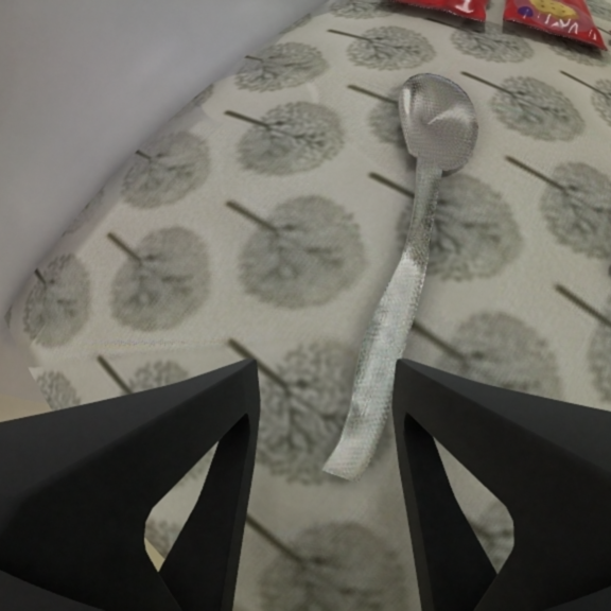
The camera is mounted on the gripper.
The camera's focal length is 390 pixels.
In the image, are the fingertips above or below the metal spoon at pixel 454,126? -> below
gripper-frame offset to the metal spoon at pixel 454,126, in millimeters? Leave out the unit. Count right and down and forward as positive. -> [59, -71, 94]
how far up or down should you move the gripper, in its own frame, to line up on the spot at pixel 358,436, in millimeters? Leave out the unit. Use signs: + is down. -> 31
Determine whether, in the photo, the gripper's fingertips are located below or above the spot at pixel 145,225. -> below
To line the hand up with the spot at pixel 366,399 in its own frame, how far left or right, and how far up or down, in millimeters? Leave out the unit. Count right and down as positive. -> [13, 21]
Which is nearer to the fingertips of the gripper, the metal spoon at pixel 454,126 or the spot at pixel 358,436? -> spot at pixel 358,436
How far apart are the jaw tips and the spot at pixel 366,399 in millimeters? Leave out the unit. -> 33
